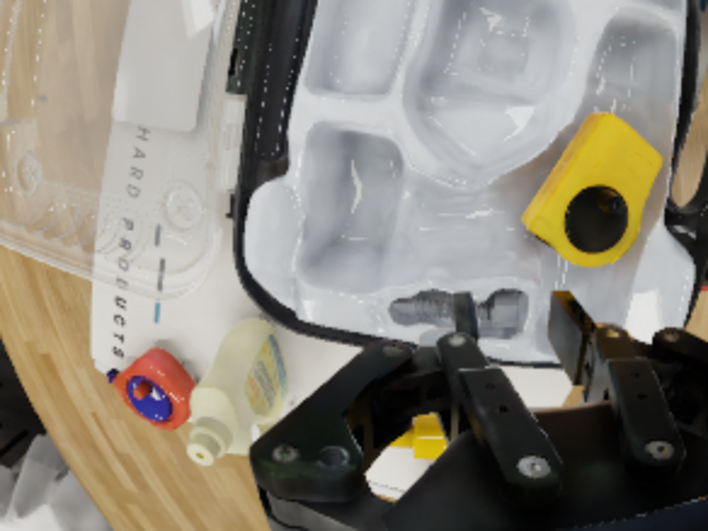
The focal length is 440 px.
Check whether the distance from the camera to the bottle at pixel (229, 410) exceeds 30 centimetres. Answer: No.
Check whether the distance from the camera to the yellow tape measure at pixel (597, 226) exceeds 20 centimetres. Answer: No.
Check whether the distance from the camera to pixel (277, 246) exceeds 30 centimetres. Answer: No.
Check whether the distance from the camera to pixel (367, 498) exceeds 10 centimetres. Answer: No.
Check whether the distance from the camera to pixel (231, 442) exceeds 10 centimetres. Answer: Yes.
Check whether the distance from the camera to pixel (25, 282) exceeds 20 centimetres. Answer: Yes.
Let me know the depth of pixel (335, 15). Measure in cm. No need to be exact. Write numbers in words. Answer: Sixteen centimetres.
